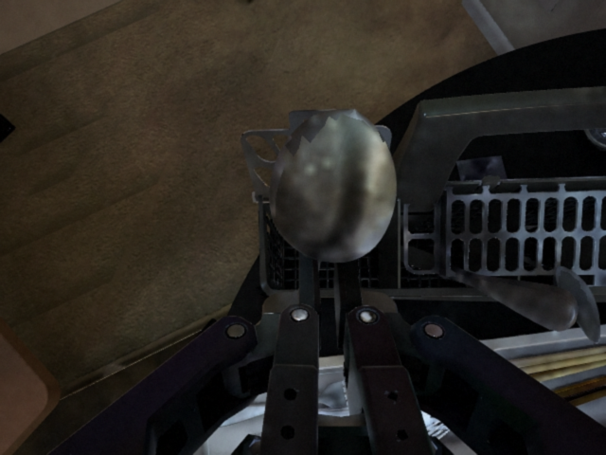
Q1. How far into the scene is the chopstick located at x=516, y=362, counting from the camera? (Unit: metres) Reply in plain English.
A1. About 0.37 m from the camera.

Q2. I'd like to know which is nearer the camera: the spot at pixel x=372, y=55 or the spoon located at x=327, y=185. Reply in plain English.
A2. Should be the spoon located at x=327, y=185.

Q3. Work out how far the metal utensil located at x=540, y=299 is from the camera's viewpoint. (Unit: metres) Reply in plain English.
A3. 0.20 m from the camera.

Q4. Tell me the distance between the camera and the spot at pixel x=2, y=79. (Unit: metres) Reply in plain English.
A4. It's about 1.38 m away.

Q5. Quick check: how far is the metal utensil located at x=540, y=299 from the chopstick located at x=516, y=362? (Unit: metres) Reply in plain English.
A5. Looks like 0.21 m.

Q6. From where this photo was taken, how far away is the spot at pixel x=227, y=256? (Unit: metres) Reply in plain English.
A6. Somewhere near 1.17 m.

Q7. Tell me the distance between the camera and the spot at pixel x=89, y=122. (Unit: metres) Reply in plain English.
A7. The camera is 1.31 m from the spot at pixel x=89, y=122.

